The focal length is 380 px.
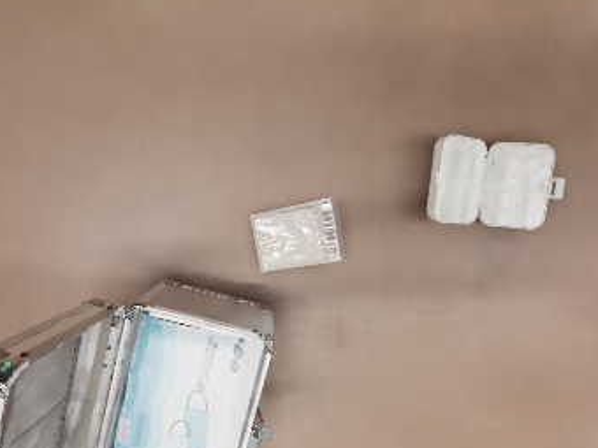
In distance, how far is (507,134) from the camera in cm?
53.2

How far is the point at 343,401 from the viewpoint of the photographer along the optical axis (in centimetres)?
54.8

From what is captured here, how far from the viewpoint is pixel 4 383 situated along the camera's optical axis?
22.7 centimetres

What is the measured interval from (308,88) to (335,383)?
40.7cm

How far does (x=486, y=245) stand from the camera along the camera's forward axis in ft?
1.78

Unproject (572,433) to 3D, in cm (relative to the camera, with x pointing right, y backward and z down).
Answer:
(39.6, -57.9, 30.6)

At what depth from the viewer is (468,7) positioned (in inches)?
20.23

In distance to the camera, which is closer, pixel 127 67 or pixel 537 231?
pixel 127 67

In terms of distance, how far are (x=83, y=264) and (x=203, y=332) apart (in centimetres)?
20.2

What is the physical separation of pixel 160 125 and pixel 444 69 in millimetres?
375

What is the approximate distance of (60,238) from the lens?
1.629ft

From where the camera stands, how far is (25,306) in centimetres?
50.0

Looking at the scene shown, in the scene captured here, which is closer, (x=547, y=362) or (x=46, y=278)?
(x=46, y=278)

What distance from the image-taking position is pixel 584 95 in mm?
536

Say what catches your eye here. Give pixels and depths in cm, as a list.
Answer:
- white open case (517, 202): 51.6 cm
- silver case (53, 420): 35.8 cm

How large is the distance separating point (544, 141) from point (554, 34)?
0.14 meters

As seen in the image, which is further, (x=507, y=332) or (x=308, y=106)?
(x=507, y=332)

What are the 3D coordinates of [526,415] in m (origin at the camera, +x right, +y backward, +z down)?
(0.327, -0.571, 0.278)
